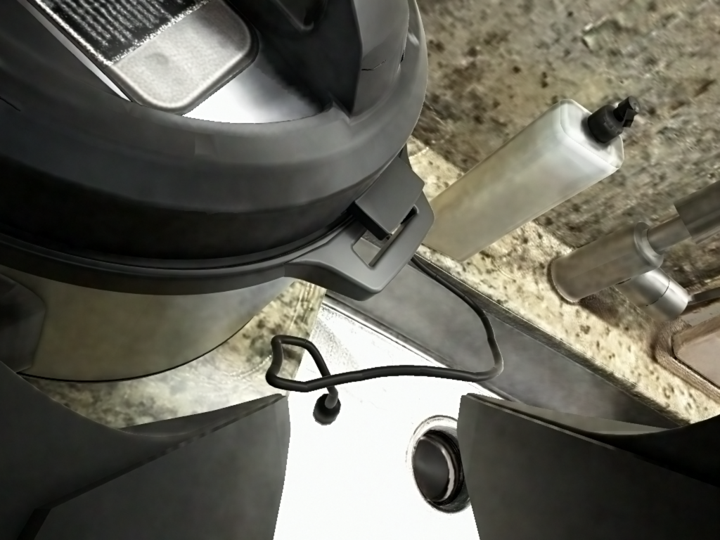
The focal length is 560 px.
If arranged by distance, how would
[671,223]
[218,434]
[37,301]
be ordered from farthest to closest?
[671,223], [37,301], [218,434]

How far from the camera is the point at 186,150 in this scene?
0.154 meters

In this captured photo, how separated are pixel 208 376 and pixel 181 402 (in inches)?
0.96

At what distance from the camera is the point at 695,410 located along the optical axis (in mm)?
650

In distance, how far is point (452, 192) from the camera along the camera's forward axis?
1.584 feet

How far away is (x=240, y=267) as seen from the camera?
0.639 feet

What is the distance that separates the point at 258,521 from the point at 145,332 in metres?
0.156

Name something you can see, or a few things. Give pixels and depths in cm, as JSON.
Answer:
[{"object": "faucet", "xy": [612, 258], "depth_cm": 54.5}, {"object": "white soap bottle", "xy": [569, 146], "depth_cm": 39.1}]

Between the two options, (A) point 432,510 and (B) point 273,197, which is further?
(A) point 432,510

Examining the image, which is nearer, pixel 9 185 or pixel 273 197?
pixel 9 185

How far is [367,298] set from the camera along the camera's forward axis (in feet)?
0.745

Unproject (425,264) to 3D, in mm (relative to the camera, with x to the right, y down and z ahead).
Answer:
(60, -6, 519)

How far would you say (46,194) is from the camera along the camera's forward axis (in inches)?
5.82

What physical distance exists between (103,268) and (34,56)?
61 millimetres

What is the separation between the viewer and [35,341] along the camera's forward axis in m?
0.231

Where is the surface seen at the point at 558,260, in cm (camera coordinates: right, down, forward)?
(21.5, -1.0, 60.9)

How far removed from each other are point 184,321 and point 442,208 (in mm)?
304

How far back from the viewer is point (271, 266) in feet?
0.660
